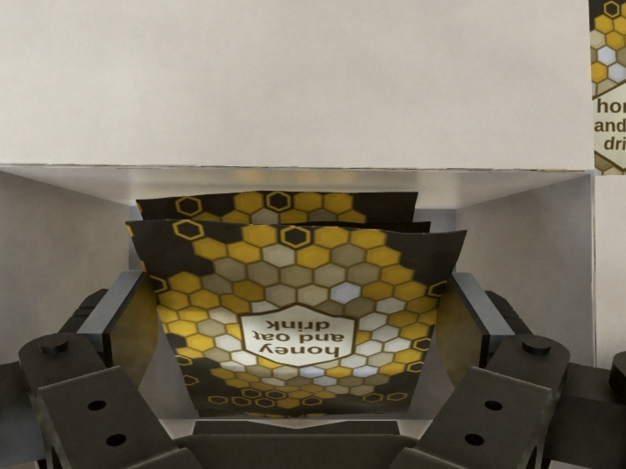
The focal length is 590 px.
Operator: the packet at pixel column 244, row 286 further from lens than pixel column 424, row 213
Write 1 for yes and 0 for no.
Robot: 0
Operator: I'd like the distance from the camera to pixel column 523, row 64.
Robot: around 13.2cm
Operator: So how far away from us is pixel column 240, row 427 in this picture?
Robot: around 9.0cm
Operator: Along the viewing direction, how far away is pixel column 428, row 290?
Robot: around 14.9cm
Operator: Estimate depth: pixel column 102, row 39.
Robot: around 12.9cm
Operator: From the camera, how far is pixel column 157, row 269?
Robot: around 14.5cm
